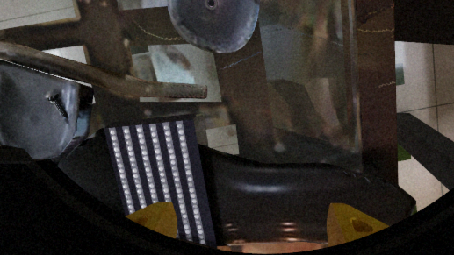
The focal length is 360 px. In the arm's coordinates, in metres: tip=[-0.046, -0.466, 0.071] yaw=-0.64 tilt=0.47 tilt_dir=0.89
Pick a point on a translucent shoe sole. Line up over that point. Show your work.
Translucent shoe sole: at (208, 15)
Going straight down, the gripper lands at: (255, 107)
Gap right in the picture ≈ -0.027 m
Gap up in the picture ≈ 0.061 m
Picture right, in the arm's axes = (cos(yaw), sin(yaw)) = (cos(-0.64), sin(-0.64)) = (0.802, -0.597)
Picture up, in the arm's axes = (-sin(yaw), cos(yaw)) = (0.597, 0.802)
Move = gap right × picture right + gap up × picture up = -0.027 × (0.802, -0.597) + 0.061 × (0.597, 0.802) = (0.015, 0.065) m
New position = tip + move = (-0.046, -0.466) + (0.015, 0.065) = (-0.031, -0.401) m
Length of the move = √(0.015² + 0.065²) = 0.067 m
Lined up before the move (within 0.02 m)? 0.067 ≥ 0.02, so no
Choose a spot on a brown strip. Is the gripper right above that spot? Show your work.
Brown strip: at (77, 67)
Going straight down, the gripper lands at: (255, 107)
Gap right in the picture ≈ -0.110 m
Gap up in the picture ≈ 0.029 m
Picture right, in the arm's axes = (cos(yaw), sin(yaw)) = (cos(-0.64), sin(-0.64)) = (0.802, -0.597)
Picture up, in the arm's axes = (-sin(yaw), cos(yaw)) = (0.597, 0.802)
Move = gap right × picture right + gap up × picture up = -0.110 × (0.802, -0.597) + 0.029 × (0.597, 0.802) = (-0.071, 0.089) m
New position = tip + move = (-0.046, -0.466) + (-0.071, 0.089) = (-0.117, -0.377) m
Length of the move = √((-0.071)² + 0.089²) = 0.114 m
Lined up (within 0.02 m)? 0.114 ≥ 0.02, so no
